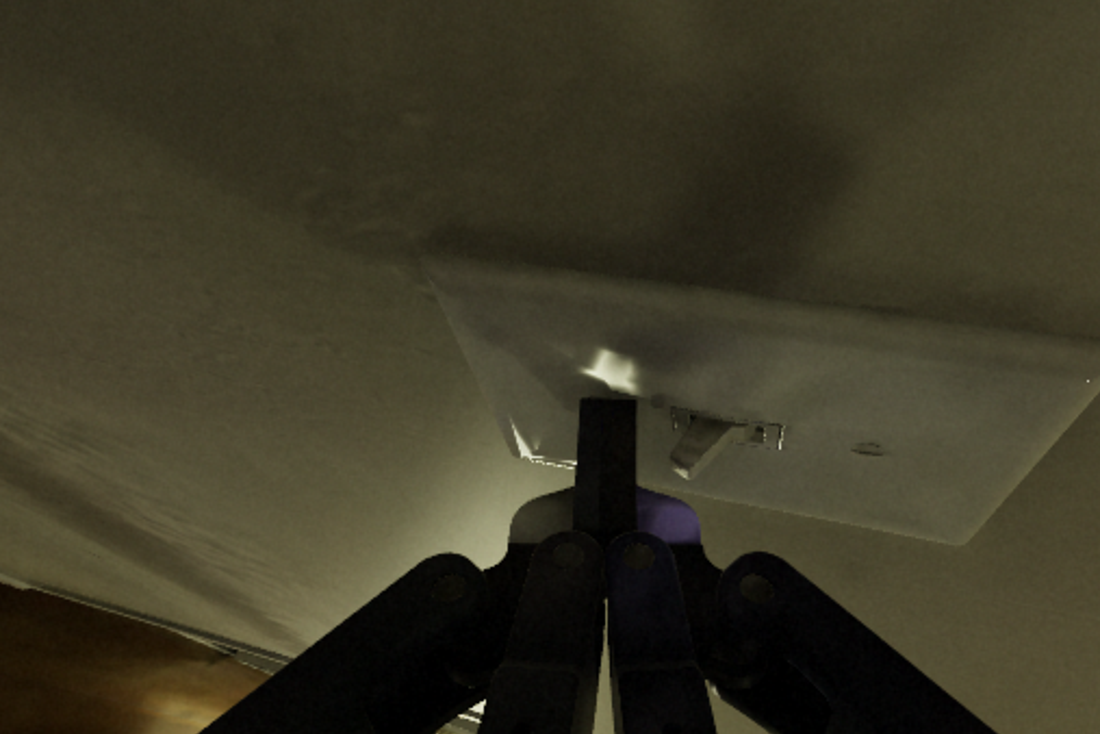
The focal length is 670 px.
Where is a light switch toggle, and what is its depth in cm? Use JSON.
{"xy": [688, 459], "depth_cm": 14.4}
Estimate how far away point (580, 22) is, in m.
0.087
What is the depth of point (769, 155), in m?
0.096
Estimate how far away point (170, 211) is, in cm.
14.6
